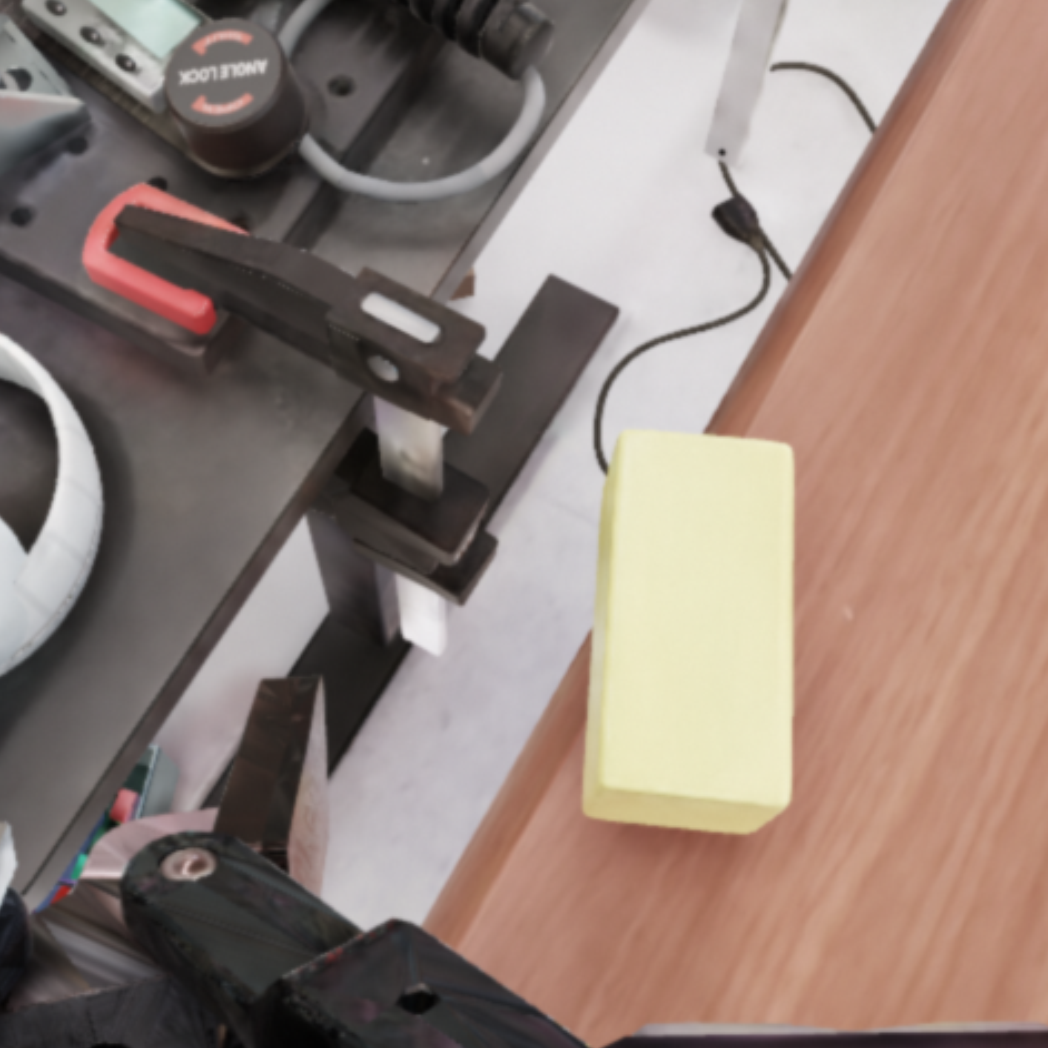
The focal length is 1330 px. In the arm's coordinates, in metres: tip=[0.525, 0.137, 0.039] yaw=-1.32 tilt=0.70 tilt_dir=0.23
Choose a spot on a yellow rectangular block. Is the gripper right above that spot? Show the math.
Yellow rectangular block: pixel (681, 693)
Where the gripper would land: (634, 753)
Gap right in the image ≈ 0.008 m
Gap up in the image ≈ 0.009 m
Image right, in the arm's axes = (cos(yaw), sin(yaw)) = (cos(-1.32), sin(-1.32)) = (0.248, -0.969)
Image up, in the arm's axes = (-sin(yaw), cos(yaw)) = (0.969, 0.248)
Move = gap right * image right + gap up * image up = 0.008 * (0.248, -0.969) + 0.009 * (0.969, 0.248) = (0.011, -0.006) m
Goal = tip + move = (0.525, 0.137) + (0.011, -0.006) = (0.536, 0.131) m
Distance to move = sqrt(0.011^2 + (-0.006)^2) = 0.013 m
Lined up (within 0.02 m)? 0.013 < 0.02, so yes
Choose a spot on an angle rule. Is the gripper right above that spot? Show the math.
Angle rule: pixel (105, 43)
Where the gripper would land: (634, 753)
Gap right in the image ≈ -0.114 m
Gap up in the image ≈ 0.201 m
Image right, in the arm's axes = (cos(yaw), sin(yaw)) = (cos(-1.32), sin(-1.32)) = (0.248, -0.969)
Image up, in the arm's axes = (-sin(yaw), cos(yaw)) = (0.969, 0.248)
Move = gap right * image right + gap up * image up = -0.114 * (0.248, -0.969) + 0.201 * (0.969, 0.248) = (0.166, 0.160) m
Goal = tip + move = (0.525, 0.137) + (0.166, 0.160) = (0.691, 0.297) m
Distance to move = sqrt(0.166^2 + 0.160^2) = 0.231 m
Lined up (within 0.02 m)? 0.231 >= 0.02, so no
